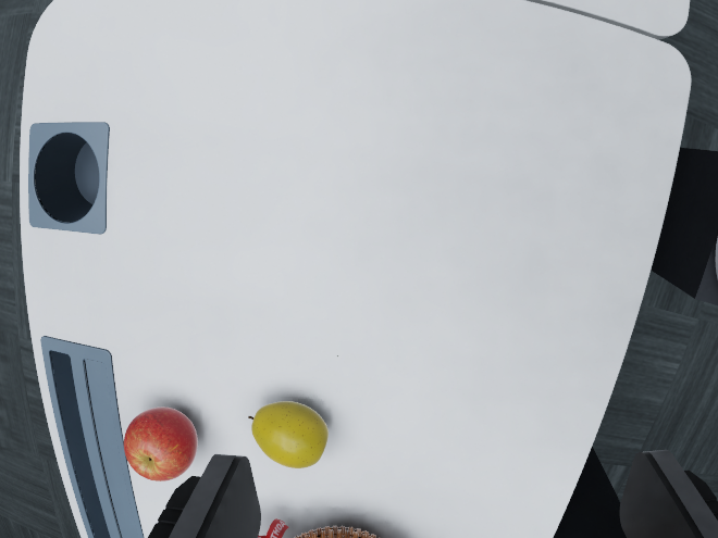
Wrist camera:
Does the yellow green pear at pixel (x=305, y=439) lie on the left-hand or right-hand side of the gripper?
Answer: Left.
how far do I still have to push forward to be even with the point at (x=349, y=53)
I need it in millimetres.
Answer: ~297 mm.
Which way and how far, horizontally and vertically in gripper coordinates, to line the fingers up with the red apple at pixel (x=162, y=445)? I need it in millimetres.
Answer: 228 mm left / 171 mm down.
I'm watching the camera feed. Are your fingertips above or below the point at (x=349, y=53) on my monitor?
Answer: Below.
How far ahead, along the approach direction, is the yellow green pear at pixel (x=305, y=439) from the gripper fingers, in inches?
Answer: ~9.6 in.
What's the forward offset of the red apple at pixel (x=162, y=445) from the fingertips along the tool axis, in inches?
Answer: ~9.2 in.
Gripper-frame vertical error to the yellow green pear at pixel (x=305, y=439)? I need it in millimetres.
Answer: 164 mm down.
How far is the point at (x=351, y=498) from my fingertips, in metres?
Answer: ~0.406 m.
